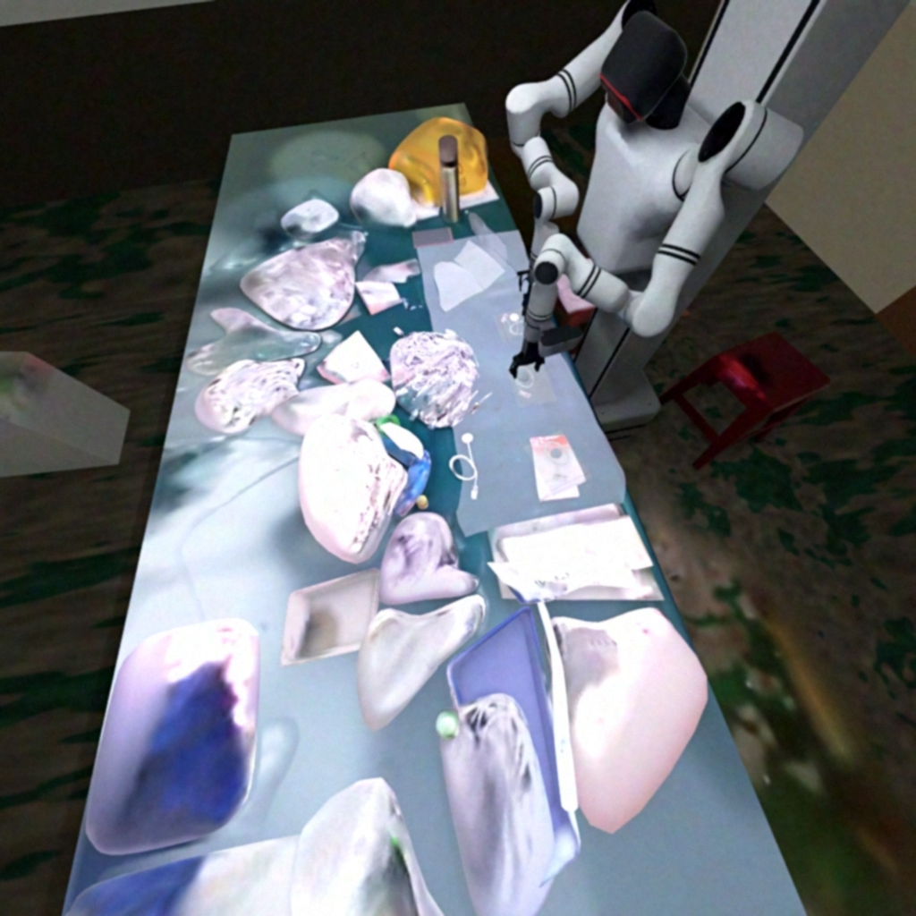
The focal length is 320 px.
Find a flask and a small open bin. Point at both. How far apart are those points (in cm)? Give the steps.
Flask: at (447, 194), depth ≈ 119.8 cm
Small open bin: at (309, 624), depth ≈ 71.2 cm
Offset across the image ≈ 137.4 cm
Depth offset = 119.8 − 71.2 = 48.6 cm
Total distance = √(offset across the image² + depth offset²) = √(137.4² + 48.6²) = 145.7 cm
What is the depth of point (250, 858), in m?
0.530
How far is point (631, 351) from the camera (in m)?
1.126
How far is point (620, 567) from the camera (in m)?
0.683
